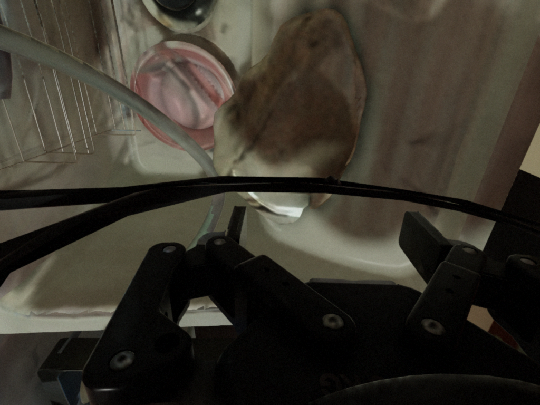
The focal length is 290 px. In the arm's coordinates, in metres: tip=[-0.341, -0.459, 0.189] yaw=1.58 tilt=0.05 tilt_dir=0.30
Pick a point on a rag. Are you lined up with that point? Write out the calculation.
Rag: at (305, 122)
Going straight down, the gripper lands at: (303, 160)
Offset right in the image ≈ -0.001 m
Offset up in the image ≈ 0.033 m
Image right, in the arm's axes = (cos(yaw), sin(yaw)) = (cos(1.58), sin(1.58)) = (-0.009, 1.000)
Image up, in the arm's axes = (-sin(yaw), cos(yaw)) = (-1.000, -0.009)
Move = offset right × image right + offset up × image up = -0.001 × (-0.009, 1.000) + 0.033 × (-1.000, -0.009) = (-0.033, -0.001) m
New position = tip + move = (-0.341, -0.459) + (-0.033, -0.001) = (-0.374, -0.460) m
Length of the move = √((-0.033)² + (-0.001)²) = 0.033 m
Lined up (within 0.02 m)? 0.033 ≥ 0.02, so no
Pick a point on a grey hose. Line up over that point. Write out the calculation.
Grey hose: at (65, 60)
Going straight down, the gripper lands at: (303, 160)
Offset right in the image ≈ -0.184 m
Offset up in the image ≈ 0.077 m
Image right, in the arm's axes = (cos(yaw), sin(yaw)) = (cos(1.58), sin(1.58)) = (-0.009, 1.000)
Image up, in the arm's axes = (-sin(yaw), cos(yaw)) = (-1.000, -0.009)
Move = offset right × image right + offset up × image up = -0.184 × (-0.009, 1.000) + 0.077 × (-1.000, -0.009) = (-0.075, -0.185) m
New position = tip + move = (-0.341, -0.459) + (-0.075, -0.185) = (-0.416, -0.644) m
Length of the move = √((-0.075)² + (-0.185)²) = 0.200 m
Lined up before the move (within 0.02 m)? 0.200 ≥ 0.02, so no
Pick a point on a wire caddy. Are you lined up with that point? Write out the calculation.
Wire caddy: at (56, 82)
Going straight down, the gripper lands at: (303, 160)
Offset right in the image ≈ -0.220 m
Offset up in the image ≈ 0.059 m
Image right, in the arm's axes = (cos(yaw), sin(yaw)) = (cos(1.58), sin(1.58)) = (-0.009, 1.000)
Image up, in the arm's axes = (-sin(yaw), cos(yaw)) = (-1.000, -0.009)
Move = offset right × image right + offset up × image up = -0.220 × (-0.009, 1.000) + 0.059 × (-1.000, -0.009) = (-0.057, -0.221) m
New position = tip + move = (-0.341, -0.459) + (-0.057, -0.221) = (-0.398, -0.680) m
Length of the move = √((-0.057)² + (-0.221)²) = 0.228 m
Lined up (within 0.02 m)? 0.228 ≥ 0.02, so no
